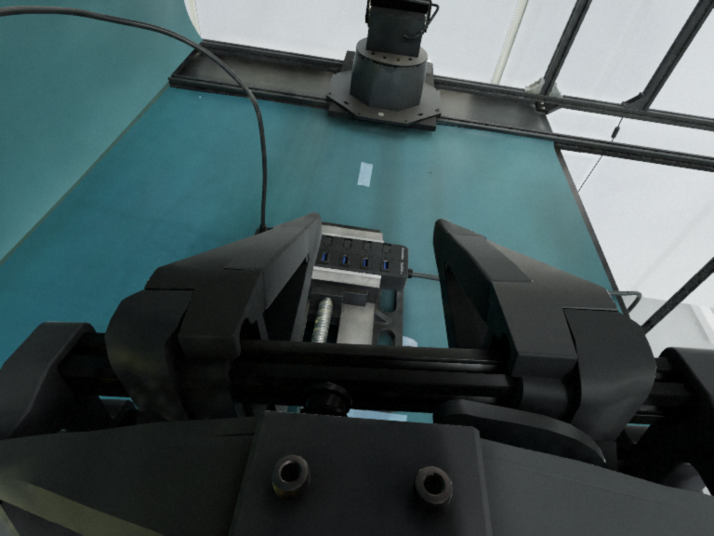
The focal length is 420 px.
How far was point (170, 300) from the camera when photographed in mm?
89

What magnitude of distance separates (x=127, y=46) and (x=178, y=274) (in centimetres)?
71.2

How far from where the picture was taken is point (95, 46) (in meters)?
0.572

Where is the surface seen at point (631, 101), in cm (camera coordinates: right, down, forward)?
(56.4, -34.1, 86.4)

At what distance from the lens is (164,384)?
8.2 centimetres

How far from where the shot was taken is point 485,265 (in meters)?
0.105

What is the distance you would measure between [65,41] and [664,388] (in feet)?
2.217

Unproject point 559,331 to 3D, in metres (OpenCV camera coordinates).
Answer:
(0.039, 0.012, 0.082)

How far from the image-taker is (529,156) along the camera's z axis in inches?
28.19

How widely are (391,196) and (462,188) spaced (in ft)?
0.377

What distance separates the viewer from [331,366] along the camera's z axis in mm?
92

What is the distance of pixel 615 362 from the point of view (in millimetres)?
78

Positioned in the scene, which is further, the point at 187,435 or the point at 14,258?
the point at 14,258

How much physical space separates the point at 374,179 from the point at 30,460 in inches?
23.14

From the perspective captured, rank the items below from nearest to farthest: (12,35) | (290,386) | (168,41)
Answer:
1. (290,386)
2. (12,35)
3. (168,41)

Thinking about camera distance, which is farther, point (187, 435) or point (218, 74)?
point (218, 74)

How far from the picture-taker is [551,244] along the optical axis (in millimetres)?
568
